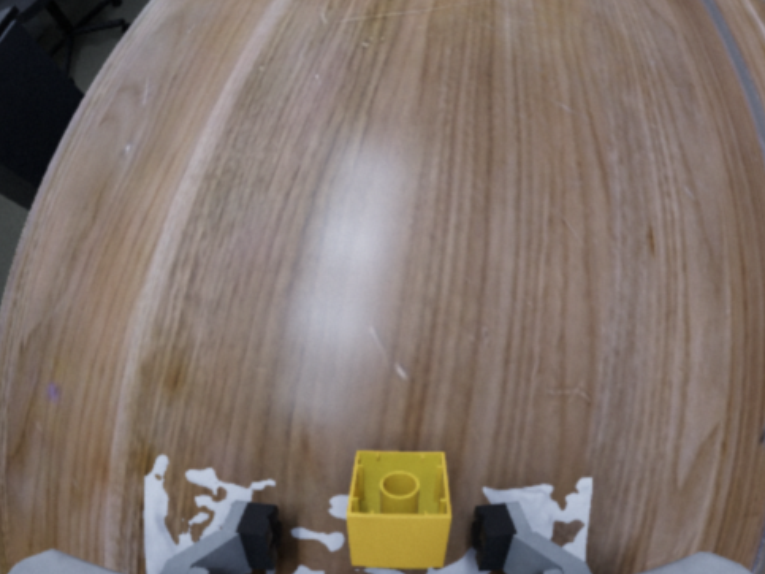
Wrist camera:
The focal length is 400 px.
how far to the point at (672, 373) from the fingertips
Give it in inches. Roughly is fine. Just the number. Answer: 6
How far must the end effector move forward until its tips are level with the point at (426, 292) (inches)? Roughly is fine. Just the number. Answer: 2
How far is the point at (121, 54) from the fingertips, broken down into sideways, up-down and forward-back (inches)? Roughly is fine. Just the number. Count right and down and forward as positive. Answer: -7, -8, 5
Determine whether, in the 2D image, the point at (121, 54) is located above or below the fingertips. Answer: Above
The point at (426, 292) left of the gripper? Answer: No
